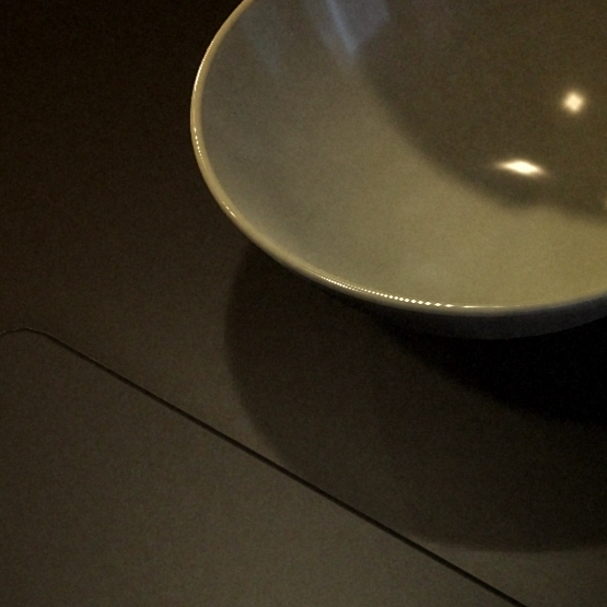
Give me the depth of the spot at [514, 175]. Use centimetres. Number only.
67.2
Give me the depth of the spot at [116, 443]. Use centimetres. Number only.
59.2
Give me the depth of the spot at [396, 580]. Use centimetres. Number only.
55.5
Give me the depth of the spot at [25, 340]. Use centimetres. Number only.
61.9
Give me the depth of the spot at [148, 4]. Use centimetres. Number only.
75.2
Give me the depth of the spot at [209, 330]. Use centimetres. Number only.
65.0
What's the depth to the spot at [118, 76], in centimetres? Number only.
72.9
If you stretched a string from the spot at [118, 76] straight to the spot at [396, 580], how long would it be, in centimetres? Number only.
23.9
